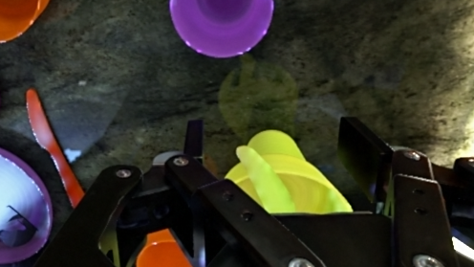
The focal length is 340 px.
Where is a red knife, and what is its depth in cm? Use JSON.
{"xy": [44, 127], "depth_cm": 39.8}
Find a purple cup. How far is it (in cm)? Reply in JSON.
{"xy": [233, 15], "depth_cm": 33.9}
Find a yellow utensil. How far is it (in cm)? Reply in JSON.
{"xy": [282, 203], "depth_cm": 25.4}
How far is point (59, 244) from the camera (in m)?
0.080
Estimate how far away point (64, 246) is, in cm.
8.0
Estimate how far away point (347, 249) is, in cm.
8.1
